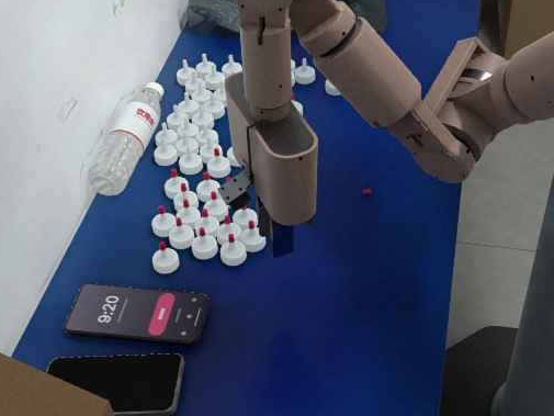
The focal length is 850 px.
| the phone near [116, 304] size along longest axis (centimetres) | 16.6 |
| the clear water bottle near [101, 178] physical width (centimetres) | 5.5 |
